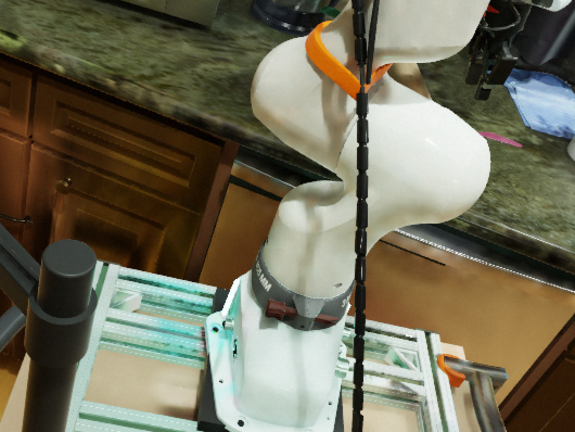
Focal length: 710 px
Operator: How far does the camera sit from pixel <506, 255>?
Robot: 110.6 centimetres.
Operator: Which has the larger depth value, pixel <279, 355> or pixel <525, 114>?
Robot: Pixel <525, 114>.
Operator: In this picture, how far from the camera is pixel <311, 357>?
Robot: 79.6 centimetres.
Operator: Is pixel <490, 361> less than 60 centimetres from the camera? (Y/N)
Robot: N.
